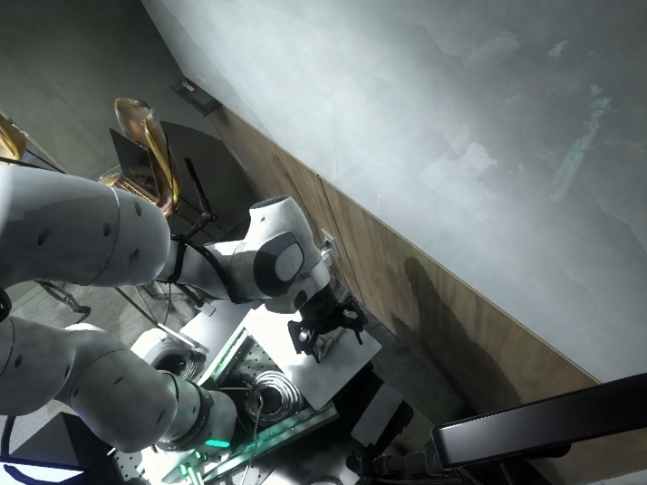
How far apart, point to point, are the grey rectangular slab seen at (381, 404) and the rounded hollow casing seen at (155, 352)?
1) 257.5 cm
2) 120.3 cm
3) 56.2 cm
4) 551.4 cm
3
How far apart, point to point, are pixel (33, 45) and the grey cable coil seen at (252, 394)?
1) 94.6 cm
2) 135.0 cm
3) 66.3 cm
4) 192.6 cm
2
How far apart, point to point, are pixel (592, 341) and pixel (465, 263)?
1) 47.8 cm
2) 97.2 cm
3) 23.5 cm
3
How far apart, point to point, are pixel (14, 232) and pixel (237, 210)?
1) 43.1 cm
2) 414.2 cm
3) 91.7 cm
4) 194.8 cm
4
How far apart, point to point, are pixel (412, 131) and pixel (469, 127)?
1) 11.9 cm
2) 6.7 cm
1
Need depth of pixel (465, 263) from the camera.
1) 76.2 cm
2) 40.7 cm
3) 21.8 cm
1
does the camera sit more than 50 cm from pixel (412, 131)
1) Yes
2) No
1
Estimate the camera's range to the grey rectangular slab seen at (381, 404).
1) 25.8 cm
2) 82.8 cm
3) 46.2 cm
2
